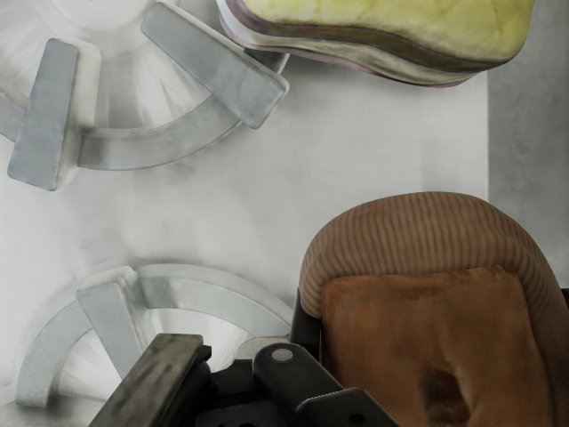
Estimate the real-world distance between the surface at (22,2) and the surface at (87,207). No need to be exact.
7 cm.
How far into the scene is the surface at (412,269), counting from the camera? No need to be exact.
13 cm.
If you measured straight from the surface at (412,269) to the surface at (3,67) with a ruler, what would you get? No need to be exact.
16 cm.
Which is nearer to us in this shot, the surface at (412,381) or the surface at (87,207)?
The surface at (412,381).
Compute the depth of the surface at (227,148) in camera coordinates. No need to be exact.
21 cm.
